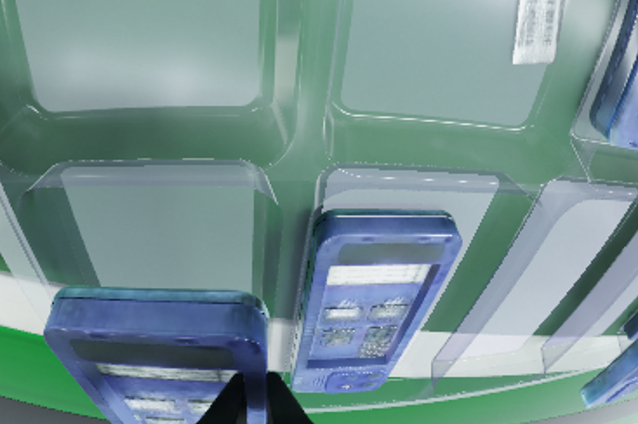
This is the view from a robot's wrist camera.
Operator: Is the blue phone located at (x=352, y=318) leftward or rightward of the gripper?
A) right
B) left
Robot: A)
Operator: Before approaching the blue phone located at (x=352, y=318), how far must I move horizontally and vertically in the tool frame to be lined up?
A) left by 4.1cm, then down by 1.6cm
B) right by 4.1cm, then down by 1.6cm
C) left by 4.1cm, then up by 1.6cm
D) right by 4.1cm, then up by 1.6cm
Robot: B)
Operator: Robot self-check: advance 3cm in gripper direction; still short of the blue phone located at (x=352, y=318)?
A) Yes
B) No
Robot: A)
